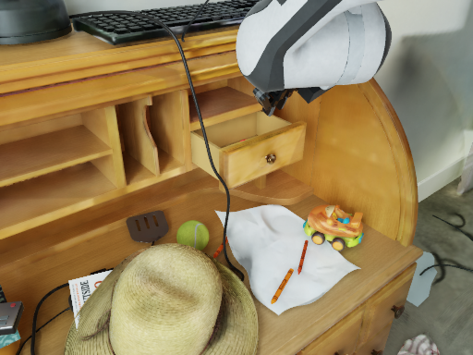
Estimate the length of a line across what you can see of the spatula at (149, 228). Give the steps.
Physical span: about 8.3 cm
Endpoints: (130, 234), (168, 224)
Apparent span = sqrt((168 - 130)^2 + (234 - 224)^2) = 39 px
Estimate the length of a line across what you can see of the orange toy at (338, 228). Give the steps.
Physical span: about 12.2 cm
Endpoints: (307, 218), (363, 236)
Apparent span = sqrt((363 - 307)^2 + (236 - 218)^2) = 59 px
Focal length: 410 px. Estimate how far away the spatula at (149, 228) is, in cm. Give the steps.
Distance from the camera = focal length * physical span / apparent span = 410 * 8.3 / 39 = 87.3 cm
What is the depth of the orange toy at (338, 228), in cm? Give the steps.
Distance from the camera = focal length * physical span / apparent span = 410 * 12.2 / 59 = 84.8 cm
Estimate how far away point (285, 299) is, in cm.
72.2
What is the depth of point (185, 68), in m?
0.647
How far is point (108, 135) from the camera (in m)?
0.694
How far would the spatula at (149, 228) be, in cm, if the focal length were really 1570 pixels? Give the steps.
Distance from the camera = focal length * physical span / apparent span = 1570 * 8.3 / 39 = 334.1 cm
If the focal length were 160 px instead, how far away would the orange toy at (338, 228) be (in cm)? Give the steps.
Distance from the camera = focal length * physical span / apparent span = 160 * 12.2 / 59 = 33.1 cm
